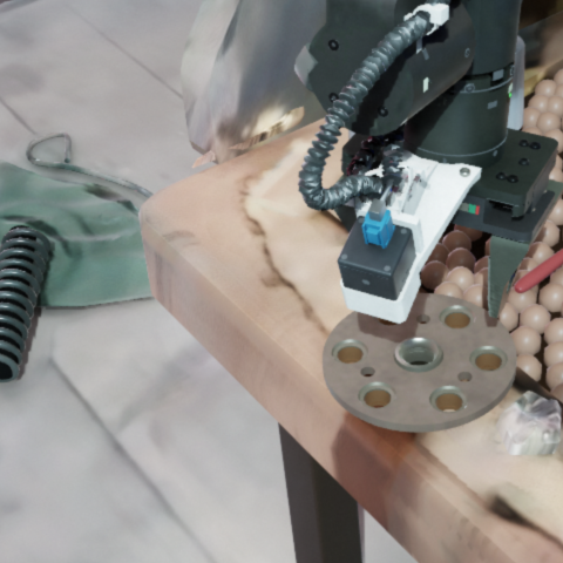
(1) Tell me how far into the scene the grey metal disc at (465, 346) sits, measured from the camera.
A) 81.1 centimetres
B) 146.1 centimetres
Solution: A) 81.1 centimetres
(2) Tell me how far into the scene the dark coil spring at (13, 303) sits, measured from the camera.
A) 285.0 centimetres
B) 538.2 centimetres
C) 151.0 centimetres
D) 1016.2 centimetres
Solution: C) 151.0 centimetres
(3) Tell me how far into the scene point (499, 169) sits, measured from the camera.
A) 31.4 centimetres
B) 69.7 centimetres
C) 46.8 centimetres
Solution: B) 69.7 centimetres
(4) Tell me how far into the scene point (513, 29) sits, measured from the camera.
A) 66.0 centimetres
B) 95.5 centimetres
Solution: A) 66.0 centimetres
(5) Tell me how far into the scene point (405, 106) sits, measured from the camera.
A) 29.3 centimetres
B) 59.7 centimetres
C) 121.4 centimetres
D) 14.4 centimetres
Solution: B) 59.7 centimetres
